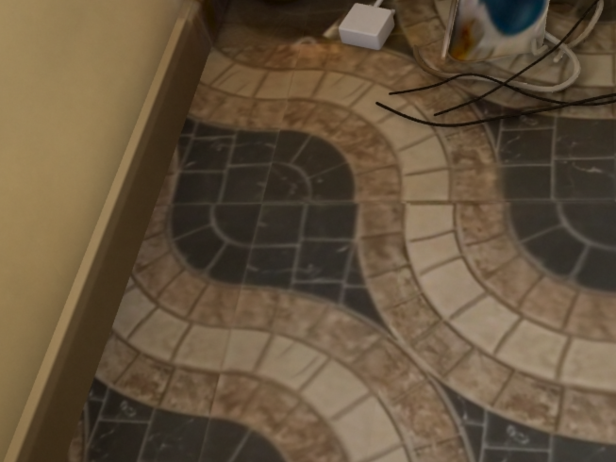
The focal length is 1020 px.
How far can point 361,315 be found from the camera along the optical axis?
1.087 metres

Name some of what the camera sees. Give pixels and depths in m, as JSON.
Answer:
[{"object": "white charger", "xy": [361, 33], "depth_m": 1.325}]

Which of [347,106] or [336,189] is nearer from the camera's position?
[336,189]

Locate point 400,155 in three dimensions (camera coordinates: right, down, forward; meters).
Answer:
(0.110, -0.090, 1.216)

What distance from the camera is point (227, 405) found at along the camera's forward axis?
1.052 metres

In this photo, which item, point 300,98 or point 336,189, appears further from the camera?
point 300,98

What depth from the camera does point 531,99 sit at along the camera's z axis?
1.226 metres

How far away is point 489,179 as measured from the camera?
3.820ft

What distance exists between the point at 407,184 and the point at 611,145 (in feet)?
0.752

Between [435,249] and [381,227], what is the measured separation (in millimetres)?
70

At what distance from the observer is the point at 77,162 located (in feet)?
3.575

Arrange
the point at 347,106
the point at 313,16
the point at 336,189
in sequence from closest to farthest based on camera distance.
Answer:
the point at 336,189 → the point at 347,106 → the point at 313,16

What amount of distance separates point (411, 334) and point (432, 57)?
413 millimetres

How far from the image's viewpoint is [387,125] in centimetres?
125.0

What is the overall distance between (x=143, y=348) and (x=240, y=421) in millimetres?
154

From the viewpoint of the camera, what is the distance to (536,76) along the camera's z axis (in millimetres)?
1247

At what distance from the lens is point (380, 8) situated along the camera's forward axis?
1344mm

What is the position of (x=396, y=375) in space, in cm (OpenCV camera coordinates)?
(8.9, 14.6, 103.3)
